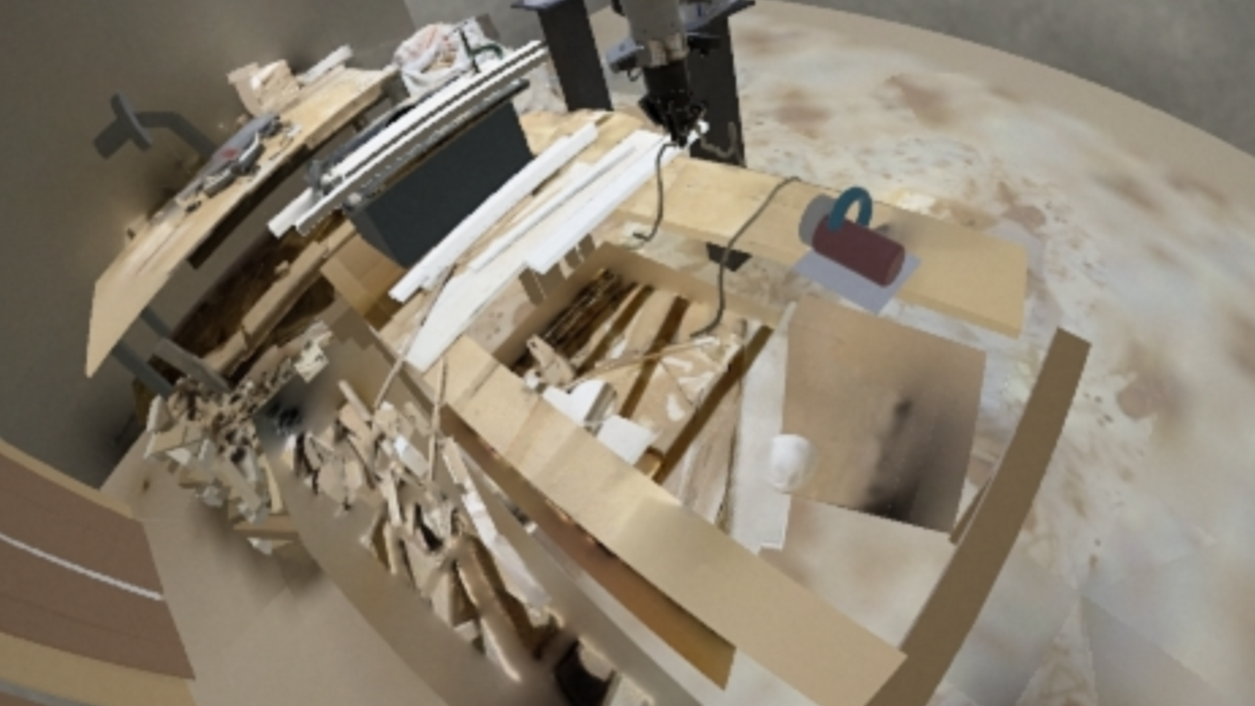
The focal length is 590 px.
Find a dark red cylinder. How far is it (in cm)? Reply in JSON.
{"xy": [857, 259], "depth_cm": 93.6}
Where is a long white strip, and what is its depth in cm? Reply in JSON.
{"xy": [406, 142], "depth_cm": 106.7}
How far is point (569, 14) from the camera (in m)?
1.61
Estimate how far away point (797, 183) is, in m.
1.17
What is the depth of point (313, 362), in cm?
131.3
